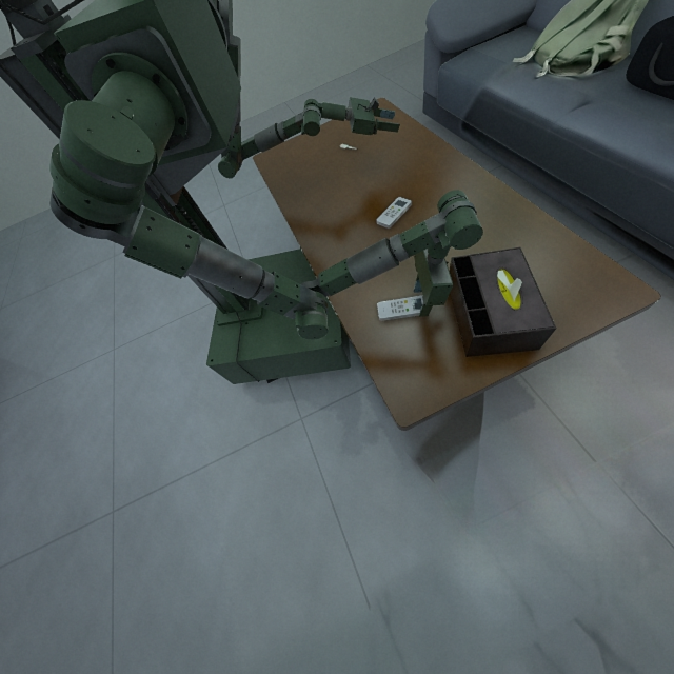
Query: Is distance camera to pixel (x=435, y=7) smaller than 300 cm?
Result: Yes.
Query: From where this photo was taken, how far away is the white remote control at (x=383, y=309)? Answer in centimeters. Digits only.
Result: 82
Query: how far is it the pale green backpack at (x=567, y=51) to the white remote control at (x=383, y=309)
Answer in centimeters. Digits only.
Result: 149
Query: What depth would a depth sensor at the camera report for the dark tissue box organizer at (x=474, y=273)? Answer in centimeters. Digits only.
Result: 73
Query: Along the viewing direction, how far away is pixel (x=313, y=187)? Answer in centimeters. Digits only.
Result: 119
Query: At what distance from the camera does the pale green backpack at (x=567, y=51) appear? Answer in centimeters. Digits only.
Result: 128
Query: Is pixel (x=276, y=319) located more distant from the camera compared to pixel (x=411, y=243)?
Result: Yes.
Query: Is pixel (x=445, y=38) nearer the camera than pixel (x=315, y=255), or is it the reverse?
Result: pixel (x=315, y=255)
